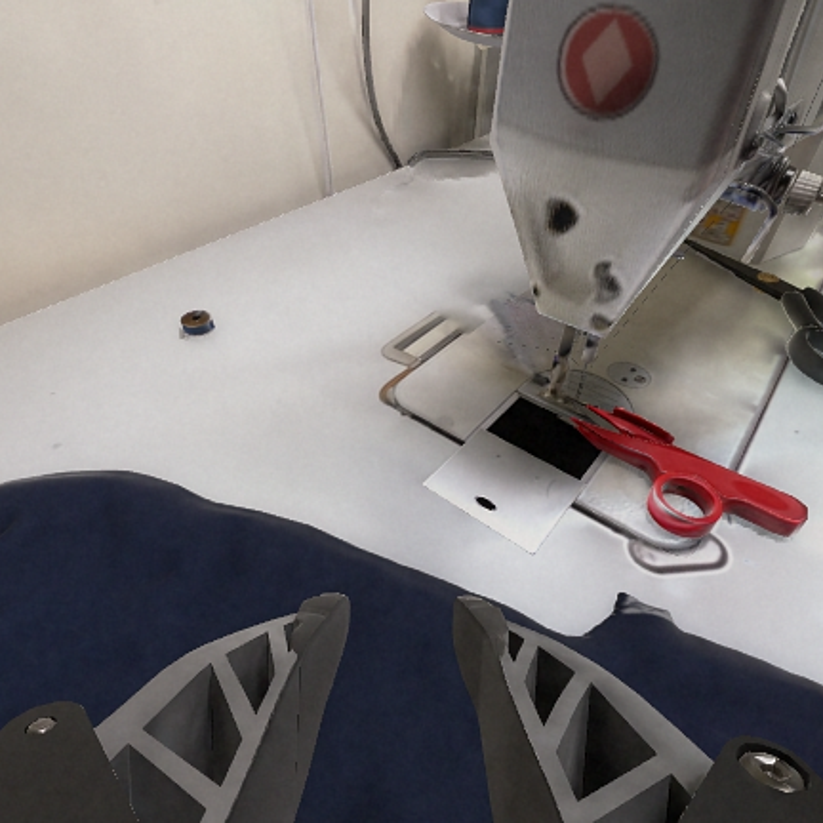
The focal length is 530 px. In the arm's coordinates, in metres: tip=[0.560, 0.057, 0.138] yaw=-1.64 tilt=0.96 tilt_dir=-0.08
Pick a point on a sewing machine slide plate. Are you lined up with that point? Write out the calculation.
Sewing machine slide plate: pixel (492, 494)
Going straight down, the gripper lands at: (399, 741)
Offset right in the image ~ 0.040 m
Offset up in the image ~ 0.114 m
Image right, in the arm's axes = (cos(yaw), sin(yaw)) = (cos(-1.64), sin(-1.64)) = (-0.069, -0.998)
Image up, in the arm's axes = (-sin(yaw), cos(yaw)) = (0.998, -0.069)
Move = offset right * image right + offset up * image up = 0.040 * (-0.069, -0.998) + 0.114 * (0.998, -0.069) = (0.111, -0.048) m
Target = tip + move = (0.560, 0.057) + (0.111, -0.048) = (0.671, 0.009) m
Distance to move = sqrt(0.111**2 + (-0.048)**2) = 0.121 m
Lined up (within 0.02 m)? 0.121 >= 0.02, so no
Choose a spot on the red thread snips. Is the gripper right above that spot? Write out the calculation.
Red thread snips: pixel (648, 452)
Going straight down, the gripper lands at: (399, 741)
Offset right in the image ~ 0.119 m
Offset up in the image ~ 0.137 m
Image right, in the arm's axes = (cos(yaw), sin(yaw)) = (cos(-1.64), sin(-1.64)) = (-0.069, -0.998)
Image up, in the arm's axes = (-sin(yaw), cos(yaw)) = (0.998, -0.069)
Move = offset right * image right + offset up * image up = 0.119 * (-0.069, -0.998) + 0.137 * (0.998, -0.069) = (0.129, -0.128) m
Target = tip + move = (0.560, 0.057) + (0.129, -0.128) = (0.689, -0.071) m
Distance to move = sqrt(0.129**2 + (-0.128)**2) = 0.182 m
Lined up (within 0.02 m)? 0.182 >= 0.02, so no
